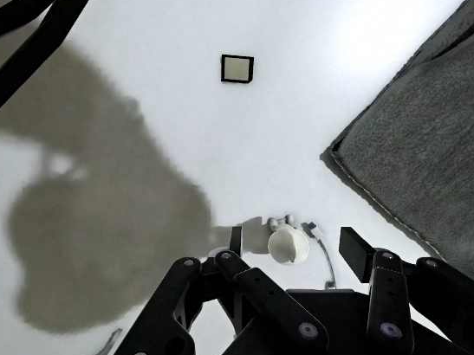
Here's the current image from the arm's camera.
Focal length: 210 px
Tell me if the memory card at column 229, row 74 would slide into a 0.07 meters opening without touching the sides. yes
